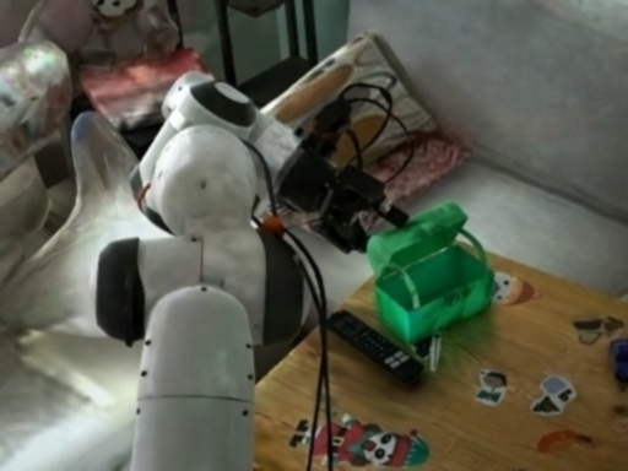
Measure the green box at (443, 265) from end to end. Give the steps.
Actual size ≈ 15.0 cm
Endpoints: (375, 297), (482, 247)
Apparent size = √((482 − 375)² + (297 − 247)²) = 118 px
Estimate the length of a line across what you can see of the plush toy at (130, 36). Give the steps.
Actual size ≈ 17.8 cm
Endpoints: (95, 36), (178, 36)
Apparent size = 178 − 95 = 83 px
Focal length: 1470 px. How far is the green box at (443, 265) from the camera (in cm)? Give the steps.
Distance from the camera = focal length × actual size / apparent size = 1470 × 15.0 / 118 = 186.9 cm
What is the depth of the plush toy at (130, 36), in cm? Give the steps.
Distance from the camera = focal length × actual size / apparent size = 1470 × 17.8 / 83 = 315.3 cm
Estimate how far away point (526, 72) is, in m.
2.948
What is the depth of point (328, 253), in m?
2.892
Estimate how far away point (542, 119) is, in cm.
295.5
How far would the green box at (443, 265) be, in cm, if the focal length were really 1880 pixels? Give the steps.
Distance from the camera = focal length × actual size / apparent size = 1880 × 15.0 / 118 = 239.0 cm
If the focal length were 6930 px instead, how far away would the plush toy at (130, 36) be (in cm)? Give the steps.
Distance from the camera = focal length × actual size / apparent size = 6930 × 17.8 / 83 = 1486.2 cm
